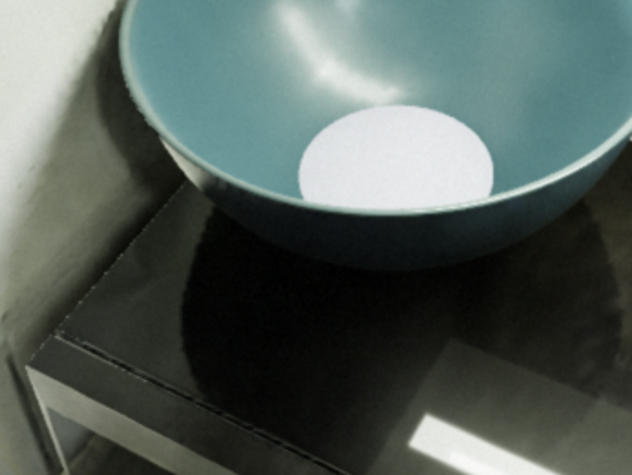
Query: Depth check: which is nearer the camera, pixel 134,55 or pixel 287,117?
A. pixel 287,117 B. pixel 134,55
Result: B
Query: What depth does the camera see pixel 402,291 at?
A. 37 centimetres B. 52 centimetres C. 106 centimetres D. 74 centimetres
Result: D
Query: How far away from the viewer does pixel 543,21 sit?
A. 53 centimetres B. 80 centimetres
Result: B
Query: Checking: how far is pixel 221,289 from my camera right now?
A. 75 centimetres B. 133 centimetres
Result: A
